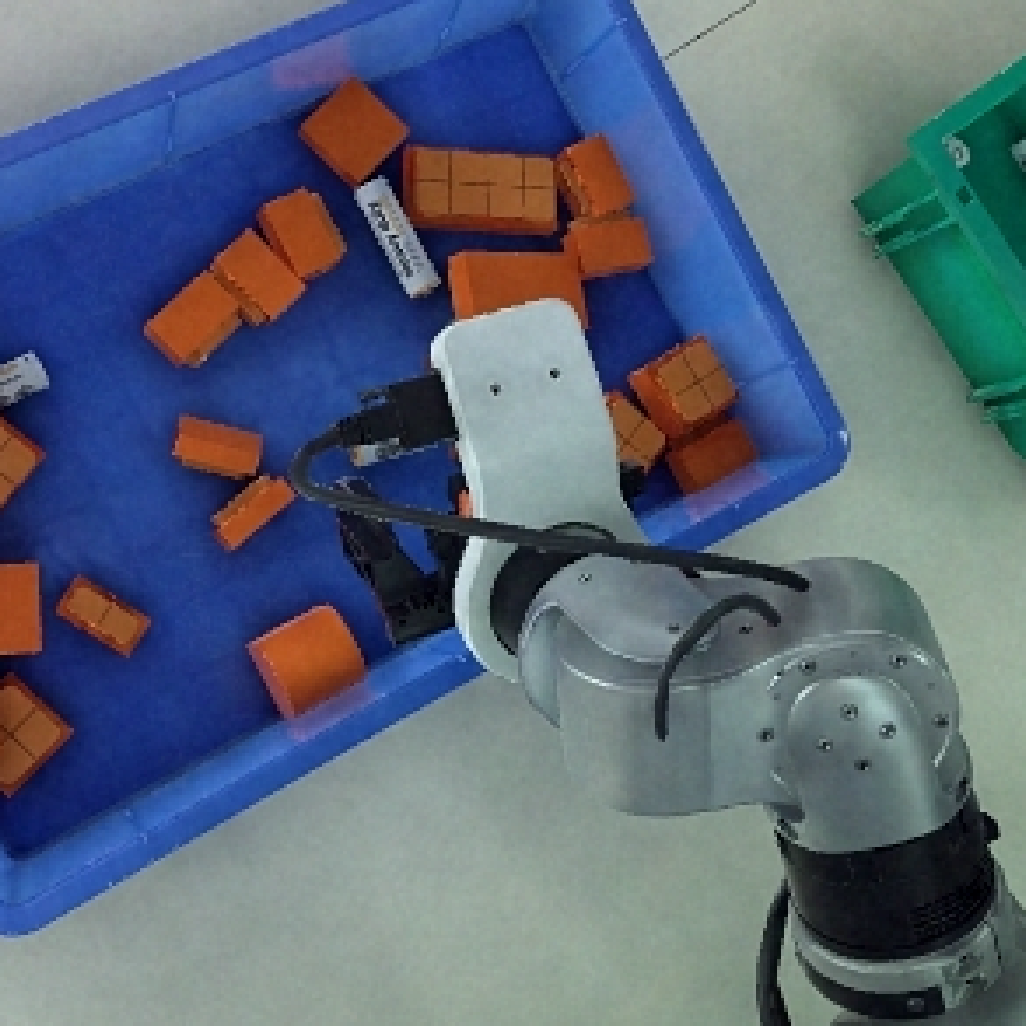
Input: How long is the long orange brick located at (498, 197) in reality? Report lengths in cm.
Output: Around 6.4 centimeters long.
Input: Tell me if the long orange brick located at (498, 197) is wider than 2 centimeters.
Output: yes
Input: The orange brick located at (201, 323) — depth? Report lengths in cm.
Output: Looks like 61.1 centimeters.
